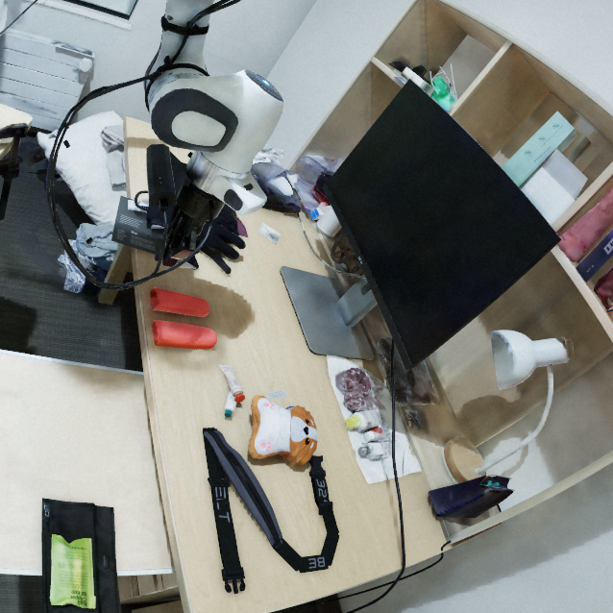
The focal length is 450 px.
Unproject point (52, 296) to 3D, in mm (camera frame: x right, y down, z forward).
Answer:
(-943, -40, 1490)

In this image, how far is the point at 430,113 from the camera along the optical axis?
85.3 cm

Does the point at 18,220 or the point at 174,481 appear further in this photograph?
the point at 18,220

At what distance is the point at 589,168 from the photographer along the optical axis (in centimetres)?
90.8

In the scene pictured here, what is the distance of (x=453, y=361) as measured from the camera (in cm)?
114.4

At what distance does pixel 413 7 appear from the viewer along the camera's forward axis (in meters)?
1.105

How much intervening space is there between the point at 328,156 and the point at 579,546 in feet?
4.416

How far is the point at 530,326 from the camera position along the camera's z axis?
0.991 m

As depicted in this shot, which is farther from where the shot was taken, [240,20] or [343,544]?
[240,20]

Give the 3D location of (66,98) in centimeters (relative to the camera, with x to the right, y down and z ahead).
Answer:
(-113.1, -103.3, 180.8)

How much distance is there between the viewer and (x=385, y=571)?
67.3 centimetres

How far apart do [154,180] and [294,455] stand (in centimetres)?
46.5

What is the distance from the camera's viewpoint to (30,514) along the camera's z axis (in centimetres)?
46.7

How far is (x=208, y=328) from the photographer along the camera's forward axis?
77.1cm

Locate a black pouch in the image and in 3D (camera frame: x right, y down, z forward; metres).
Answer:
(68,514), at (-0.307, 0.281, 0.494)

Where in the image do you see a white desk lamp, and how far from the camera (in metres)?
(510,358), 0.809 metres

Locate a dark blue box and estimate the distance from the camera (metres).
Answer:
(598, 253), 0.693 metres

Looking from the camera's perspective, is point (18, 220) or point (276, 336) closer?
point (276, 336)

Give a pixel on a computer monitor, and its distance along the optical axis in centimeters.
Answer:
[440, 249], 78.3 centimeters

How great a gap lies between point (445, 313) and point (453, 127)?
1.187 ft

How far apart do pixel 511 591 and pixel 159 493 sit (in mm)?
882
